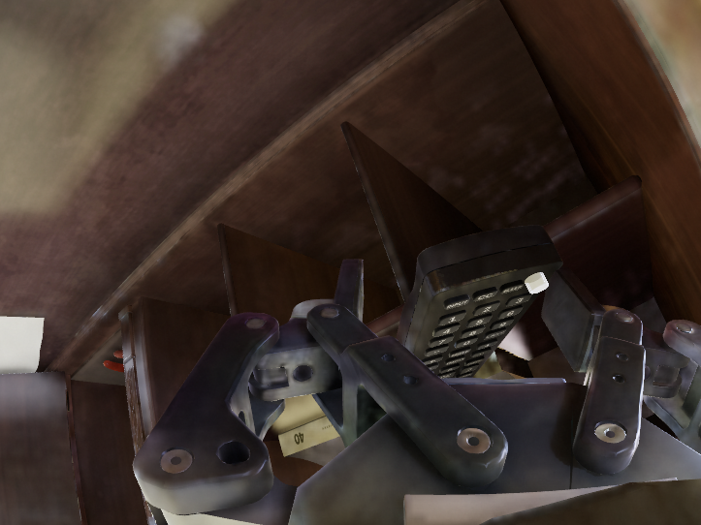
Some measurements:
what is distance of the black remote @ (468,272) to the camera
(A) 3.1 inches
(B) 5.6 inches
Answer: B
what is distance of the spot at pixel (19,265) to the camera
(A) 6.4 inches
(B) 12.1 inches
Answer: B
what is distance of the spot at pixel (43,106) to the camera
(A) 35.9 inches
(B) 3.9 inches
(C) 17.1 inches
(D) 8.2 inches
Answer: D
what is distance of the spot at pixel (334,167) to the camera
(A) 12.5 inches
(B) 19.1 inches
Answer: A
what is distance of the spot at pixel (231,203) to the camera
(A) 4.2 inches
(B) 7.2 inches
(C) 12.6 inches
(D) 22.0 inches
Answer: C
